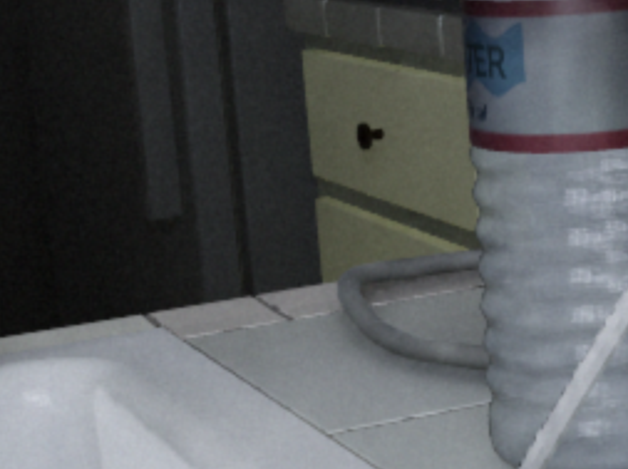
The z-distance from the camera to the spot at pixel column 433, row 239 is 83 inches.
For the spot at pixel column 63, row 366 versus the thin whitish rod at column 599, row 361, closer to the camera is the thin whitish rod at column 599, row 361.
As the crow flies, the thin whitish rod at column 599, row 361 to the spot at pixel column 63, row 366 is 11 inches.
From the camera, the spot at pixel column 269, row 199 is more distant than the spot at pixel column 527, row 43 by 74 inches.
